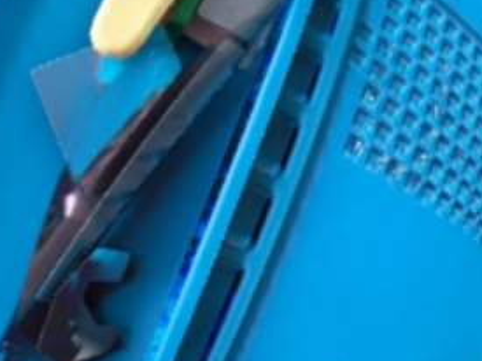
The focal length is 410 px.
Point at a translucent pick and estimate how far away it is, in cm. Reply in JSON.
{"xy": [106, 113], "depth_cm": 8.0}
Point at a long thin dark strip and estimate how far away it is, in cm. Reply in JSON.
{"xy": [176, 123], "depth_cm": 8.2}
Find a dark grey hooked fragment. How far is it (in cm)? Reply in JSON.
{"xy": [69, 318], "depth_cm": 8.7}
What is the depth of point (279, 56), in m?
0.083
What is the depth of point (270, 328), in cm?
10.4
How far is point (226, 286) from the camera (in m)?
0.099
